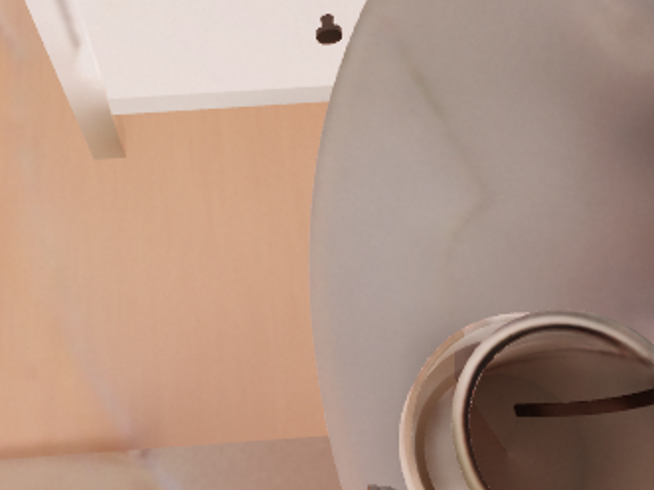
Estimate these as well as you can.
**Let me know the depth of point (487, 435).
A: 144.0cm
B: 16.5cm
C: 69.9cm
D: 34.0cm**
D

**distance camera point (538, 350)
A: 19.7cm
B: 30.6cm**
B

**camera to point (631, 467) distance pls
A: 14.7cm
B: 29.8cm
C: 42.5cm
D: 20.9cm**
B

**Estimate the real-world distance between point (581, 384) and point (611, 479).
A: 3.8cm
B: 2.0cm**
A

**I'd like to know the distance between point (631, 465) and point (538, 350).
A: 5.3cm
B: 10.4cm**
A

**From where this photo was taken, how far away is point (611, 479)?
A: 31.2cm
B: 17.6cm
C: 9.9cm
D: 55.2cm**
A

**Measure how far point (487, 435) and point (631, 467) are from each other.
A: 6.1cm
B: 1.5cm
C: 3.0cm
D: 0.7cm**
A

